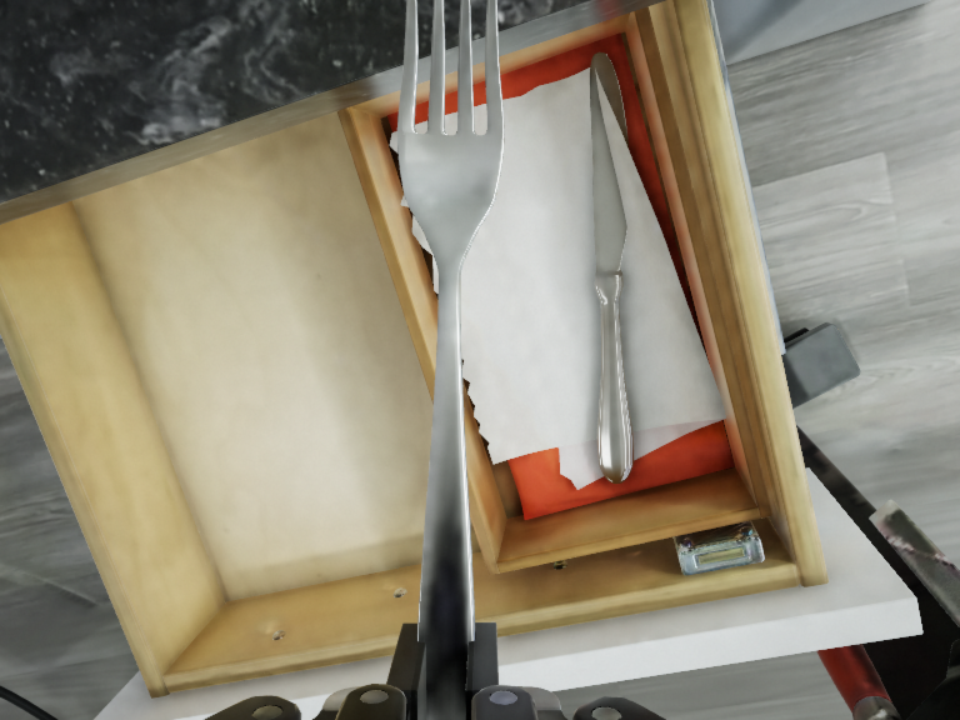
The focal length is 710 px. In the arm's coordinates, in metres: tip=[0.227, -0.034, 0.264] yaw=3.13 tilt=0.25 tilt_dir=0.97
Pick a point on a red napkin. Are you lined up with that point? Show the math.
Red napkin: pixel (533, 489)
Where the gripper would land: (525, 397)
Offset right in the picture ≈ 0.005 m
Offset up in the picture ≈ -0.057 m
Picture right, in the arm's axes = (cos(yaw), sin(yaw)) = (cos(3.13), sin(3.13)) = (-1.000, 0.012)
Picture up, in the arm's axes = (-sin(yaw), cos(yaw)) = (-0.012, -1.000)
Move = offset right × picture right + offset up × picture up = 0.005 × (-1.000, 0.012) + (-0.057) × (-0.012, -1.000) = (-0.004, 0.057) m
Goal = tip + move = (0.227, -0.034) + (-0.004, 0.057) = (0.223, 0.023) m
Distance to move = √((-0.004)² + 0.057²) = 0.057 m
Lined up (within 0.02 m)? 0.057 ≥ 0.02, so no
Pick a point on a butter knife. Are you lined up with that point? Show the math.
Butter knife: pixel (610, 215)
Where the gripper would land: (525, 397)
Offset right in the picture ≈ 0.044 m
Offset up in the picture ≈ 0.104 m
Picture right, in the arm's axes = (cos(yaw), sin(yaw)) = (cos(3.13), sin(3.13)) = (-1.000, 0.012)
Picture up, in the arm's axes = (-sin(yaw), cos(yaw)) = (-0.012, -1.000)
Move = offset right × picture right + offset up × picture up = 0.044 × (-1.000, 0.012) + 0.104 × (-0.012, -1.000) = (-0.045, -0.103) m
Goal = tip + move = (0.227, -0.034) + (-0.045, -0.103) = (0.182, -0.137) m
Distance to move = √((-0.045)² + (-0.103)²) = 0.112 m
Lined up (within 0.02 m)? 0.112 ≥ 0.02, so no
